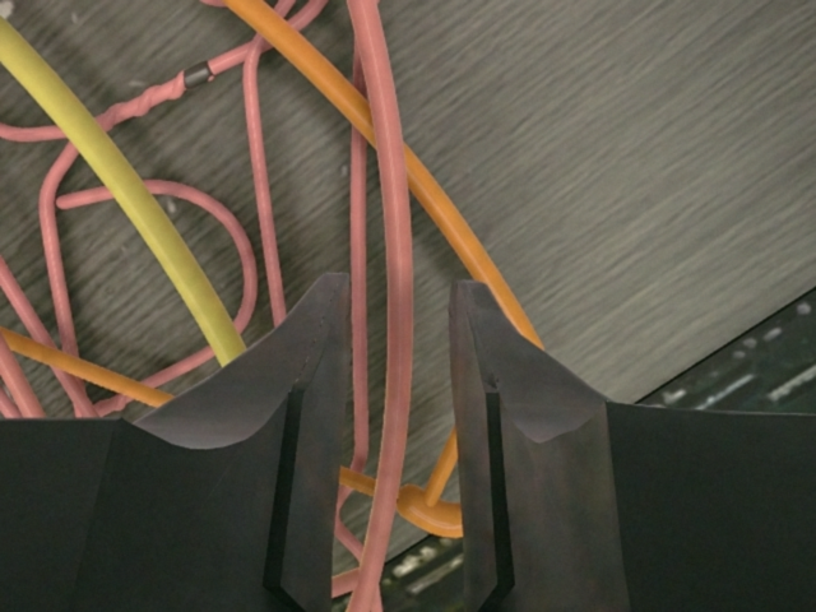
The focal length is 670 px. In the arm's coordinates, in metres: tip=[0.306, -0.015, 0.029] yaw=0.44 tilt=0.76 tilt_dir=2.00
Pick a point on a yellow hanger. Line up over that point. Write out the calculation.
Yellow hanger: pixel (102, 161)
Going straight down, the gripper lands at: (401, 257)
Error right in the picture: about -0.068 m
Error up in the picture: about 0.021 m
Picture right, in the arm's axes = (cos(yaw), sin(yaw)) = (cos(0.44), sin(0.44)) = (0.905, 0.426)
Picture up, in the arm's axes = (-sin(yaw), cos(yaw)) = (-0.426, 0.905)
Move = error right * picture right + error up * picture up = -0.068 * (0.905, 0.426) + 0.021 * (-0.426, 0.905) = (-0.070, -0.010) m
Goal = tip + move = (0.306, -0.015) + (-0.070, -0.010) = (0.236, -0.025) m
Distance to move = sqrt((-0.070)^2 + (-0.010)^2) = 0.071 m
Lined up before the move (within 0.02 m)? 0.071 >= 0.02, so no
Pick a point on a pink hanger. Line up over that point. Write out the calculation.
Pink hanger: pixel (386, 106)
Going straight down, the gripper lands at: (401, 257)
Error right in the picture: about -0.003 m
Error up in the picture: about 0.032 m
Picture right, in the arm's axes = (cos(yaw), sin(yaw)) = (cos(0.44), sin(0.44)) = (0.905, 0.426)
Picture up, in the arm's axes = (-sin(yaw), cos(yaw)) = (-0.426, 0.905)
Move = error right * picture right + error up * picture up = -0.003 * (0.905, 0.426) + 0.032 * (-0.426, 0.905) = (-0.016, 0.028) m
Goal = tip + move = (0.306, -0.015) + (-0.016, 0.028) = (0.290, 0.013) m
Distance to move = sqrt((-0.016)^2 + 0.028^2) = 0.032 m
Lined up before the move (within 0.02 m)? 0.032 >= 0.02, so no
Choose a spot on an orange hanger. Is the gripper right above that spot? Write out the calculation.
Orange hanger: pixel (339, 89)
Going straight down, the gripper lands at: (401, 257)
Error right in the picture: about -0.014 m
Error up in the picture: about 0.036 m
Picture right, in the arm's axes = (cos(yaw), sin(yaw)) = (cos(0.44), sin(0.44)) = (0.905, 0.426)
Picture up, in the arm's axes = (-sin(yaw), cos(yaw)) = (-0.426, 0.905)
Move = error right * picture right + error up * picture up = -0.014 * (0.905, 0.426) + 0.036 * (-0.426, 0.905) = (-0.028, 0.027) m
Goal = tip + move = (0.306, -0.015) + (-0.028, 0.027) = (0.278, 0.012) m
Distance to move = sqrt((-0.028)^2 + 0.027^2) = 0.039 m
Lined up (within 0.02 m)? 0.039 >= 0.02, so no
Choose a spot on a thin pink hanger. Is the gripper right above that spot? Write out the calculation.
Thin pink hanger: pixel (253, 125)
Going straight down, the gripper lands at: (401, 257)
Error right in the picture: about -0.037 m
Error up in the picture: about 0.029 m
Picture right, in the arm's axes = (cos(yaw), sin(yaw)) = (cos(0.44), sin(0.44)) = (0.905, 0.426)
Picture up, in the arm's axes = (-sin(yaw), cos(yaw)) = (-0.426, 0.905)
Move = error right * picture right + error up * picture up = -0.037 * (0.905, 0.426) + 0.029 * (-0.426, 0.905) = (-0.046, 0.010) m
Goal = tip + move = (0.306, -0.015) + (-0.046, 0.010) = (0.260, -0.005) m
Distance to move = sqrt((-0.046)^2 + 0.010^2) = 0.047 m
Lined up (within 0.02 m)? 0.047 >= 0.02, so no
